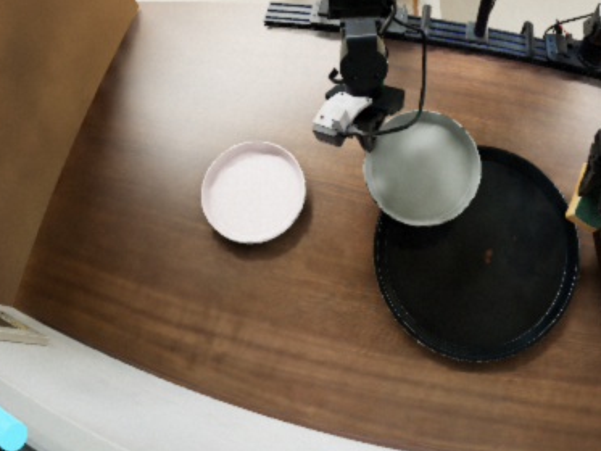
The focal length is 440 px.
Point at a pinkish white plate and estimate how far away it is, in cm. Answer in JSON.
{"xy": [236, 205], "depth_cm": 78.0}
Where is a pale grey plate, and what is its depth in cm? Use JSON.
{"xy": [439, 169], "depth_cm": 65.0}
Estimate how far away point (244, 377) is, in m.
0.67
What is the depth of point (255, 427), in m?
0.55
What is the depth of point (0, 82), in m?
0.70
